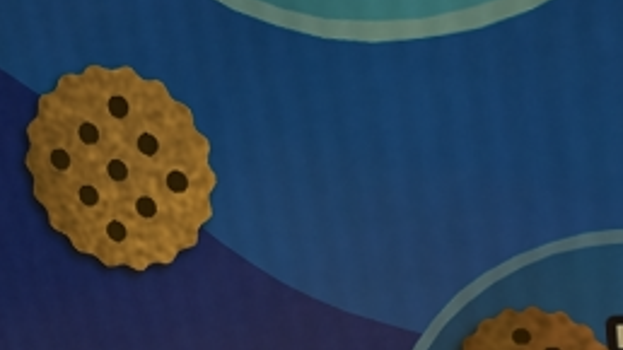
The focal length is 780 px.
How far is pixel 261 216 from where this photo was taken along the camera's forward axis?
0.105 metres

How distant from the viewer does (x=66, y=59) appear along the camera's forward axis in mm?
110

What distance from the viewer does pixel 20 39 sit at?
11.2cm

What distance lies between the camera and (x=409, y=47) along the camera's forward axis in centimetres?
9.5

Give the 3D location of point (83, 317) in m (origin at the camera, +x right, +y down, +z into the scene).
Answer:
(-0.034, 0.022, 0.117)

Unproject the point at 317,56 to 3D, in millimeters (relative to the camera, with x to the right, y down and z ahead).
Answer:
(1, -14, 99)

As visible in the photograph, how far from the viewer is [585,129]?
0.091 m

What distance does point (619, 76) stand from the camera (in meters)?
0.089

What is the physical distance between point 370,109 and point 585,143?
0.026 meters

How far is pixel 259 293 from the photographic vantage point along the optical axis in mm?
107

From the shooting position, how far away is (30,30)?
111 mm

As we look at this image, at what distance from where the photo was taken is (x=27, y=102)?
0.113 m

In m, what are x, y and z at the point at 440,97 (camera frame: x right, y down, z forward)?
(0.016, -0.009, 0.095)
